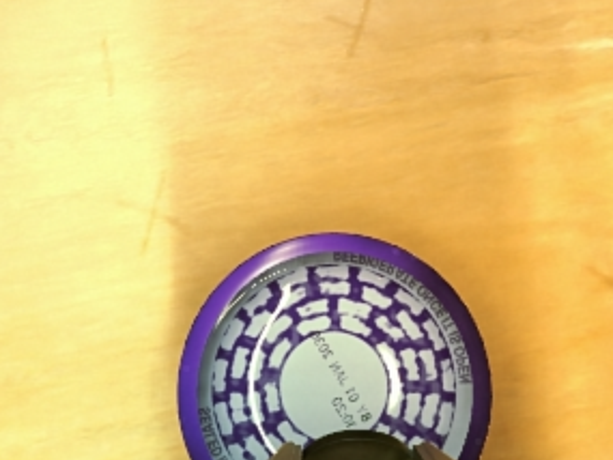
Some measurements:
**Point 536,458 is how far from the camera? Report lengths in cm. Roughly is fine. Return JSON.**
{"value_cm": 16}

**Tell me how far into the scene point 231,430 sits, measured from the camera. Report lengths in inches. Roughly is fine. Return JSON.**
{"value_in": 6}

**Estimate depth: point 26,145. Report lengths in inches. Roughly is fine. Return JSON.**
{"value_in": 7}

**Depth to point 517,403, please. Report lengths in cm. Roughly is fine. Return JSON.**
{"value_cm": 16}

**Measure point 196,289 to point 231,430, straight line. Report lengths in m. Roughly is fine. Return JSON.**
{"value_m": 0.03}

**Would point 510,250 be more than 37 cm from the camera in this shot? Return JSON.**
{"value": false}

